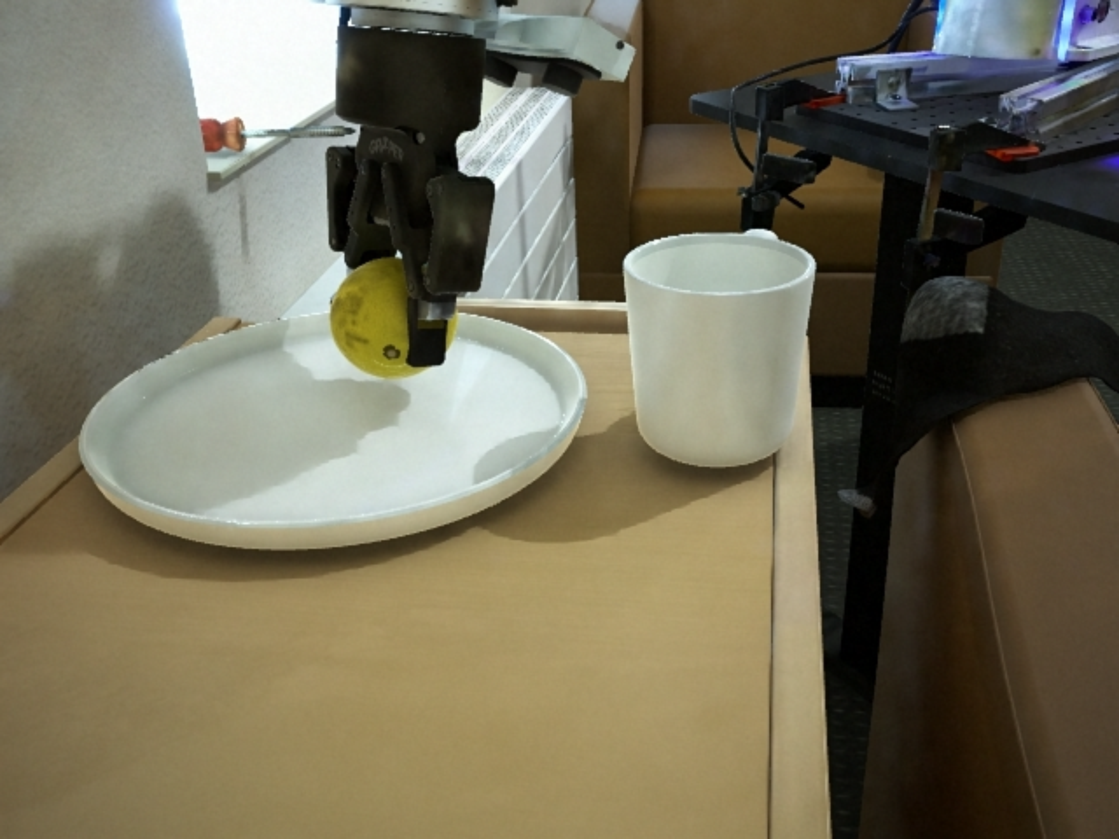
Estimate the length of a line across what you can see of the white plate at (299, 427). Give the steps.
True span: about 25.9 cm
Edge pixels: (82, 460), (585, 397)
Apparent span = sqrt((585 - 82)^2 + (460 - 397)^2) = 507 px
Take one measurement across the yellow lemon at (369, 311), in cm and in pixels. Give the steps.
True span: about 6.1 cm
Edge pixels: (358, 267), (387, 379)
Apparent span = sqrt((387 - 358)^2 + (379 - 267)^2) = 116 px
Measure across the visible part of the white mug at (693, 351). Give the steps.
True span: about 8.3 cm
Edge pixels: (631, 357), (803, 342)
Apparent span = sqrt((803 - 631)^2 + (357 - 342)^2) = 173 px
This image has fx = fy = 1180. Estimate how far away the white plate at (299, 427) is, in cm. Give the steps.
Depth = focal length * true span / apparent span = 1180 * 25.9 / 507 = 60.3 cm
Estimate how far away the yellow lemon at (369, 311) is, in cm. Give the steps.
Depth = focal length * true span / apparent span = 1180 * 6.1 / 116 = 62.1 cm
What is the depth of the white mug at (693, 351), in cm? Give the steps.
Depth = focal length * true span / apparent span = 1180 * 8.3 / 173 = 56.6 cm
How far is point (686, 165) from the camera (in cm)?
225.4
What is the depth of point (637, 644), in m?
0.469
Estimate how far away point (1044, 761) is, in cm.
45.9
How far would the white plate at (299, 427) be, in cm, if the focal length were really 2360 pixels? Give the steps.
Depth = focal length * true span / apparent span = 2360 * 25.9 / 507 = 120.6 cm
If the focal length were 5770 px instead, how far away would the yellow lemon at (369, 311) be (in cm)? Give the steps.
Depth = focal length * true span / apparent span = 5770 * 6.1 / 116 = 303.4 cm
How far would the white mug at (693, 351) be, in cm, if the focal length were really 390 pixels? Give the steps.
Depth = focal length * true span / apparent span = 390 * 8.3 / 173 = 18.7 cm
